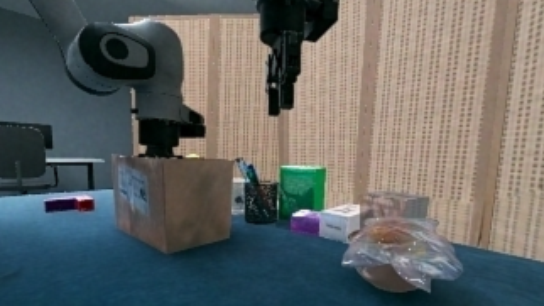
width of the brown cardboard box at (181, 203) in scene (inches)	6.1
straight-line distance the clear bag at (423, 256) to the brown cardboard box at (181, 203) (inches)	13.7
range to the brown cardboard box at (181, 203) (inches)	17.1
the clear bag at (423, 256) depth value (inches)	10.5
